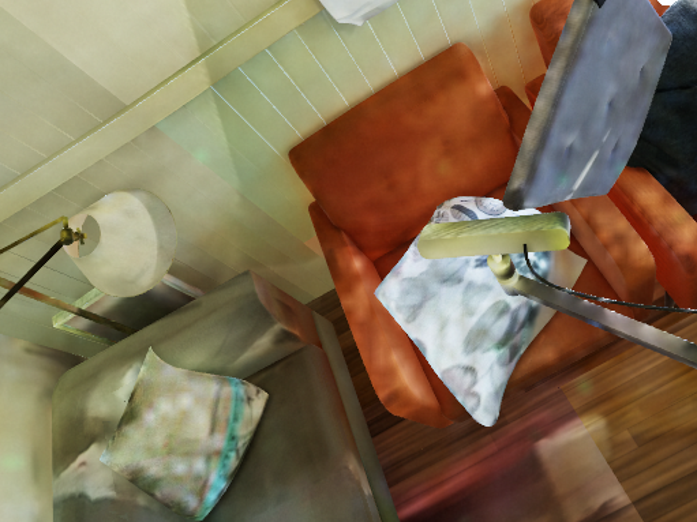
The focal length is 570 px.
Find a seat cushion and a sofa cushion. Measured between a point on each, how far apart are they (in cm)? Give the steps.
Seat cushion: at (573, 160), depth ≈ 103.8 cm
Sofa cushion: at (161, 451), depth ≈ 156.8 cm
Offset across the image ≈ 120.6 cm
Depth offset = 156.8 - 103.8 = 53.0 cm
Distance = √(offset across the image² + depth offset²) = √(120.6² + 53.0²) = 131.7 cm
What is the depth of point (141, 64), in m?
1.275
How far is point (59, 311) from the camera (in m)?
1.858
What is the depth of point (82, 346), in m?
2.064
